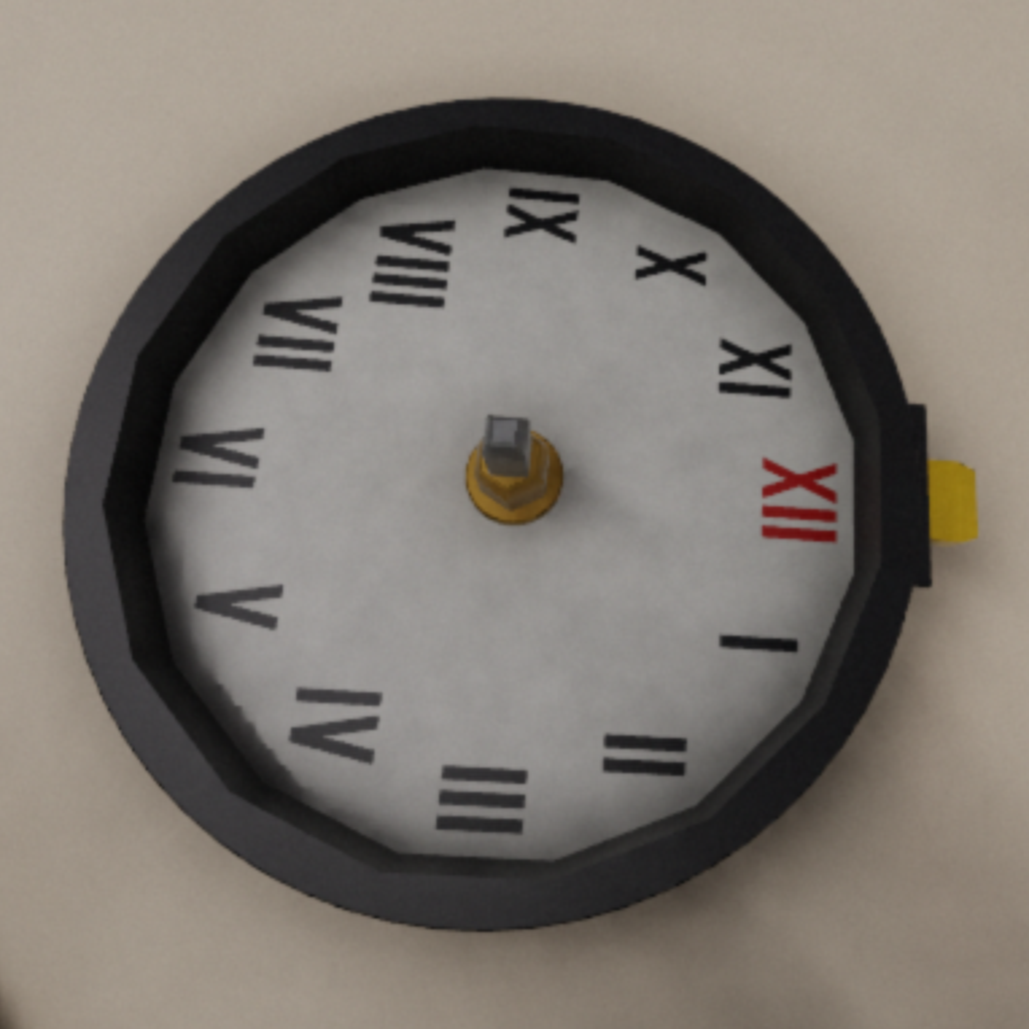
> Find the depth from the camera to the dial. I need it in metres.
0.11 metres
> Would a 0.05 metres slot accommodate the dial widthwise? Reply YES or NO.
NO
